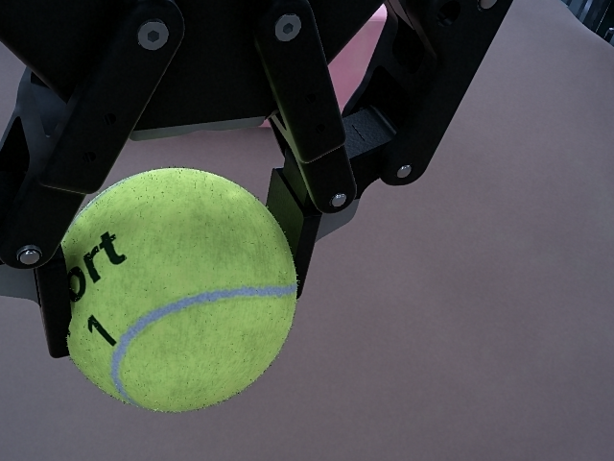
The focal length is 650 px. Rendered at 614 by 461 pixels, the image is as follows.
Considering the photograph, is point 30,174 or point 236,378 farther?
point 236,378

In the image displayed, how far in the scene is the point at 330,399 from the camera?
407 millimetres

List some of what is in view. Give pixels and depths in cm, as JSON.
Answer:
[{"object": "tennis ball", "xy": [219, 289], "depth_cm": 15.6}]

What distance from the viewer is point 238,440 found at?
376 mm

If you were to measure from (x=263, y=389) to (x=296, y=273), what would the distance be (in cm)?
23.3

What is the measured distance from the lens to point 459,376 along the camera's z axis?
436 millimetres

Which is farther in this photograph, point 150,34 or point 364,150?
point 364,150

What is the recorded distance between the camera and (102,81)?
11.3cm

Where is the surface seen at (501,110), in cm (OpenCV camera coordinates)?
(21.0, -12.9, 71.2)

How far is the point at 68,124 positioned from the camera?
11.7 centimetres

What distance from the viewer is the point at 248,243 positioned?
0.164m

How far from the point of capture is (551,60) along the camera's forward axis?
2.712ft

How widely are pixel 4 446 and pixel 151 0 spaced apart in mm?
319

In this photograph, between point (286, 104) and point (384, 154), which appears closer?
point (286, 104)

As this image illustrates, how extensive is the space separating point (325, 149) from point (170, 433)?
27.3 cm

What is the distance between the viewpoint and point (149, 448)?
0.363m

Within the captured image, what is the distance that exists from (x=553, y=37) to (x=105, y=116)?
2.874ft

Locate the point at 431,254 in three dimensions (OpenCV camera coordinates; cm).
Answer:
(9.9, 1.9, 52.2)
